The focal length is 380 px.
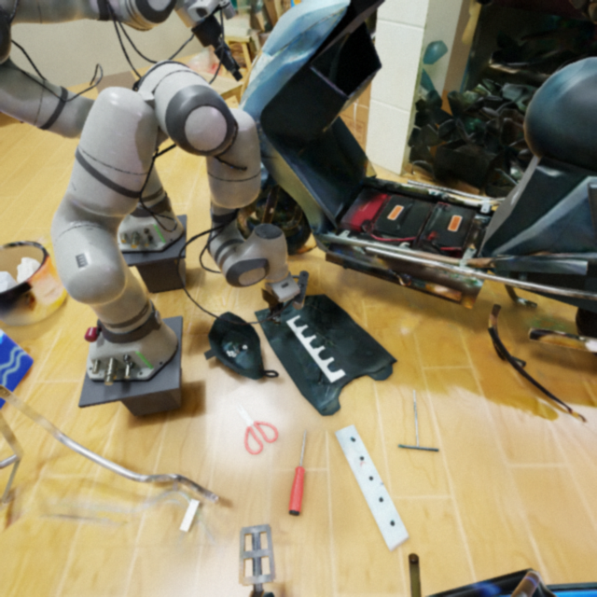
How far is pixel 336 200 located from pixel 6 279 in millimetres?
1174

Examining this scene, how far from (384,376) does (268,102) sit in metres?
0.793

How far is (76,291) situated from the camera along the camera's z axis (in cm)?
63.3

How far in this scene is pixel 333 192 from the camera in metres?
1.106

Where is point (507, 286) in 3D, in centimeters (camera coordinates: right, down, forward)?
(67.6, -3.8, 121.2)

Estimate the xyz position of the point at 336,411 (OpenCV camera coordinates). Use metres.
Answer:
(0.105, 0.316, 1.045)

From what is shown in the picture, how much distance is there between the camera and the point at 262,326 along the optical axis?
4.104 ft

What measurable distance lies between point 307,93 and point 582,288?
0.748 m

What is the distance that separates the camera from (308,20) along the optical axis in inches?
28.55

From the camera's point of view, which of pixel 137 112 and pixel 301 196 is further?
pixel 301 196

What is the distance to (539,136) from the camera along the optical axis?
2.395 ft

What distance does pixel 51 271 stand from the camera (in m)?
1.322

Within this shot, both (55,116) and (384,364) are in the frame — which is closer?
(55,116)

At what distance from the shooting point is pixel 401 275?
1.071 metres

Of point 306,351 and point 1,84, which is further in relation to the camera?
point 306,351

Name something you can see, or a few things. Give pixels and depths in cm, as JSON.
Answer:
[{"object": "black mat", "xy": [326, 326], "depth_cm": 123.8}, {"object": "bent metal bar", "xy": [10, 400], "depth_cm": 75.8}, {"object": "red handled screwdriver", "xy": [299, 474], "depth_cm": 92.8}, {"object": "black container", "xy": [248, 337], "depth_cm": 123.2}, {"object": "white slotted plastic strip", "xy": [334, 375], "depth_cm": 111.2}]

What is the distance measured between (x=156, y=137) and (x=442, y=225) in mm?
761

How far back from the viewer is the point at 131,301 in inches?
30.90
